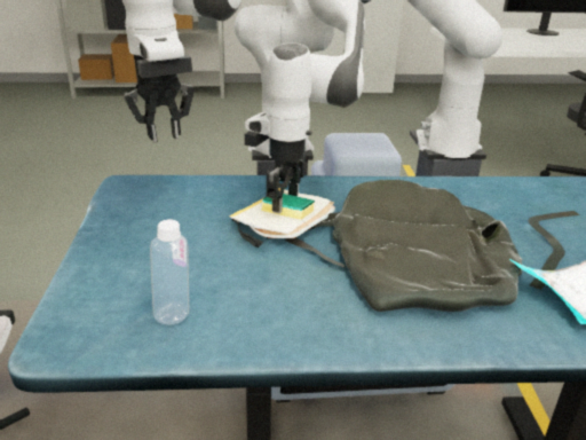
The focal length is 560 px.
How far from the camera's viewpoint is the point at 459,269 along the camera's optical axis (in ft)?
3.48

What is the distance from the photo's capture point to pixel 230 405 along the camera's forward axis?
181.0 cm

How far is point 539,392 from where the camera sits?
189.5 cm

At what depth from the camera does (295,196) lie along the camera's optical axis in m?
1.27

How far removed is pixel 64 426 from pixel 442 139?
142.0cm

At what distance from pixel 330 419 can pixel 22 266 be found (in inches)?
60.42

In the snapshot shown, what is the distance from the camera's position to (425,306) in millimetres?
972

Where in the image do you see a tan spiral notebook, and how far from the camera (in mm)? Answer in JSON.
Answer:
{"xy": [310, 224], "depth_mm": 1203}

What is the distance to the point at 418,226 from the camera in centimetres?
118.2

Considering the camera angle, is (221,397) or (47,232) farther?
(47,232)

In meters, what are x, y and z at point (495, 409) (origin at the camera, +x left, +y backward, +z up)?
(-0.656, -1.824, -0.615)

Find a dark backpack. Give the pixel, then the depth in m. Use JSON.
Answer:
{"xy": [467, 259], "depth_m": 1.095}

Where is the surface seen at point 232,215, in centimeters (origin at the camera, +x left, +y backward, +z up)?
(12.9, -120.4, 0.9)

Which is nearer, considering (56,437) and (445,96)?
(445,96)

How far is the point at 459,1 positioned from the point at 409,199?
0.55 meters

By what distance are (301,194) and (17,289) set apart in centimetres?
155.0

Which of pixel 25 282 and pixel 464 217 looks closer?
pixel 464 217

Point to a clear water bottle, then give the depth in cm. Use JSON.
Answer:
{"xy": [174, 289], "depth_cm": 89.9}

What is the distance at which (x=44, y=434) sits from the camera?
66.49 inches

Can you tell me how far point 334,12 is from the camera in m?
1.22
